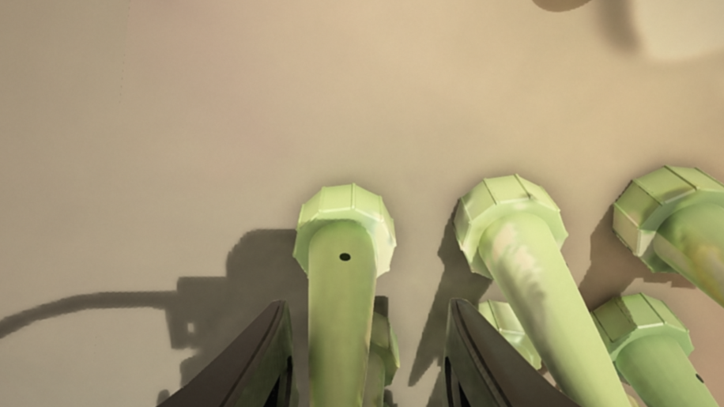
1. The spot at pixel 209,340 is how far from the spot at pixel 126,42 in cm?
11 centimeters
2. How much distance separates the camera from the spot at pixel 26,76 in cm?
13 centimeters
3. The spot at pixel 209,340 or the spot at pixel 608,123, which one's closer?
the spot at pixel 608,123
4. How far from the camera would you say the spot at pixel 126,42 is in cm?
12 centimeters
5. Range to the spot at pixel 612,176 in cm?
14 centimeters
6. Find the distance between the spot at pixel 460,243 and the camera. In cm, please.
14 centimeters
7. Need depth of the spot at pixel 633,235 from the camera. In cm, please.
14 centimeters
